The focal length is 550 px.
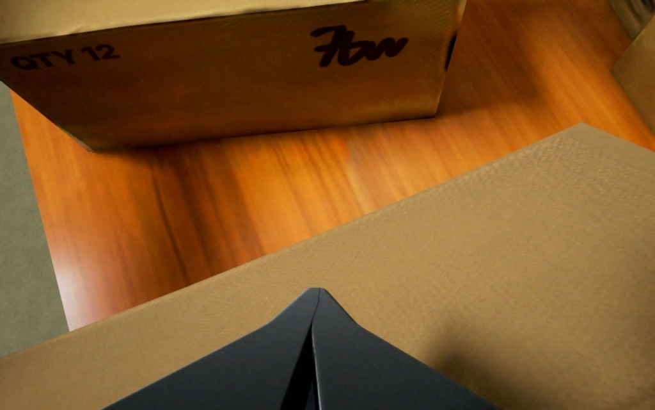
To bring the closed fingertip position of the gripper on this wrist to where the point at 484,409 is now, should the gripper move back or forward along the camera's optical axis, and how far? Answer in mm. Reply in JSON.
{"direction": "back", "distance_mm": 70}

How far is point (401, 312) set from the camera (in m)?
0.188

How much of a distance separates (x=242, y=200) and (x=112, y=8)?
17.5 cm

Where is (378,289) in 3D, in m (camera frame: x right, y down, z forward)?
(0.019, 0.031, 0.204)

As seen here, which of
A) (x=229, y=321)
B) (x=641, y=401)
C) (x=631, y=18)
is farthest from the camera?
(x=631, y=18)

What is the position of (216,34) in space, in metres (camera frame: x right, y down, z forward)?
(-0.066, -0.101, 0.329)

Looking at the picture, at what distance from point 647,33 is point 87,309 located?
1.541 ft

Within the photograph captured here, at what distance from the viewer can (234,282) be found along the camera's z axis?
0.239 m

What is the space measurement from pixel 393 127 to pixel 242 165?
0.423 feet

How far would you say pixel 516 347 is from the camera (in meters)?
0.158

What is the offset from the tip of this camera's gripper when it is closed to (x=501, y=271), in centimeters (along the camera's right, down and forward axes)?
(6.2, -0.1, 6.7)

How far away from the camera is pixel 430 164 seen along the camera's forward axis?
44.5 cm

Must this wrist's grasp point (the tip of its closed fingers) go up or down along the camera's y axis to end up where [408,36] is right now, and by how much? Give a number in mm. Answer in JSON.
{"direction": "up", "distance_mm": 130}

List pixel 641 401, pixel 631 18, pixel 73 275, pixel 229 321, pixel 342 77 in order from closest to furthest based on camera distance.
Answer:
pixel 641 401, pixel 229 321, pixel 342 77, pixel 73 275, pixel 631 18

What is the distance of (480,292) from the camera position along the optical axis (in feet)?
0.604

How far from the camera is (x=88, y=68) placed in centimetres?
35.1

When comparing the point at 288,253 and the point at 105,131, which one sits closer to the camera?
the point at 288,253

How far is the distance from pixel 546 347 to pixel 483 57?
37.1 centimetres

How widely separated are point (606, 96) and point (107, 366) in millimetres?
425

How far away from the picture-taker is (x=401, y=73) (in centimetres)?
39.2

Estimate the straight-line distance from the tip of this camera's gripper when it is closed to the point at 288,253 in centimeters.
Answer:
12.4

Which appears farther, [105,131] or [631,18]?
[631,18]

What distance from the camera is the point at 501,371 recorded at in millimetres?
153

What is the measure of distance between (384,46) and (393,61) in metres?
0.019

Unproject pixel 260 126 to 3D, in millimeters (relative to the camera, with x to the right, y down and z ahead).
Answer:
(-55, -64, 449)

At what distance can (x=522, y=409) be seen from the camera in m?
0.140
